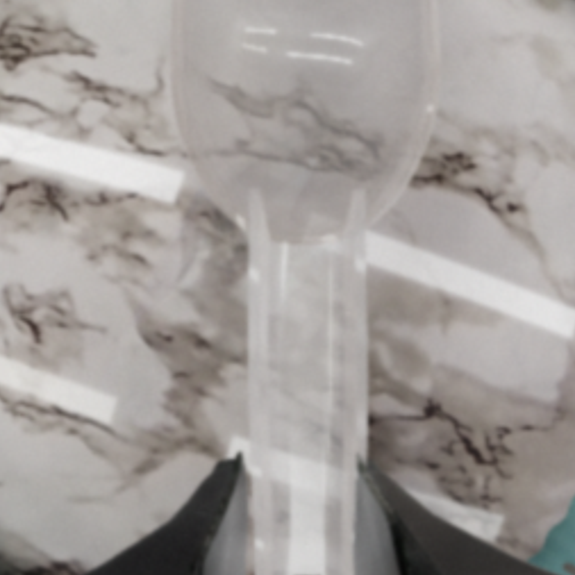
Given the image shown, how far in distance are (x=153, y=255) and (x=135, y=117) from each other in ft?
0.143

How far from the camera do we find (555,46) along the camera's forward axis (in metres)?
0.173

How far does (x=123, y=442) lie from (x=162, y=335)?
3.5 centimetres

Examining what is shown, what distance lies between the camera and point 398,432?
0.556 ft

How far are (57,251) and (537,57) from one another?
0.539 ft

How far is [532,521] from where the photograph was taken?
0.169 m

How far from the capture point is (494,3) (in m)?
0.174

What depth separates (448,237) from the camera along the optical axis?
6.74 inches

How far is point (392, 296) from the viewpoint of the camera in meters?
0.171

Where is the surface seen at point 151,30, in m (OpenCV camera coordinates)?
(-0.043, -0.082, 0.173)

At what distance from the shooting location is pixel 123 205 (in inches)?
6.75

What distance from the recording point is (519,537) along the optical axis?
0.168 meters

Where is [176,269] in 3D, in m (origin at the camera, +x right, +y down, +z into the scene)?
(-0.033, -0.006, 0.171)

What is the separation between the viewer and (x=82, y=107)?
17.2 cm

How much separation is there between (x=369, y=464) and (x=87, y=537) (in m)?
0.106

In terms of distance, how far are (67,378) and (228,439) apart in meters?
0.053

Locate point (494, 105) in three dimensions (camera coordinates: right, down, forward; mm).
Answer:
(64, -58, 172)
